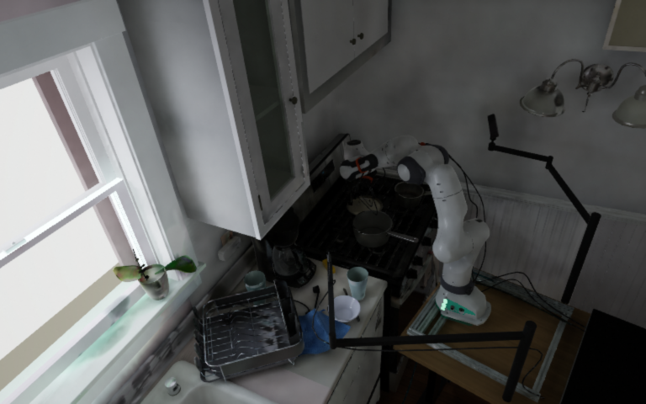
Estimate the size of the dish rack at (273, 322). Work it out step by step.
Real span ≈ 39.0 cm
Edges: (194, 348), (298, 318)
Span in the image = √((298 − 194)² + (348 − 318)²) = 108 px
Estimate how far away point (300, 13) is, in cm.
141.4
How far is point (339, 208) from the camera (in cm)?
246.6
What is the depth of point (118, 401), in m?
1.503
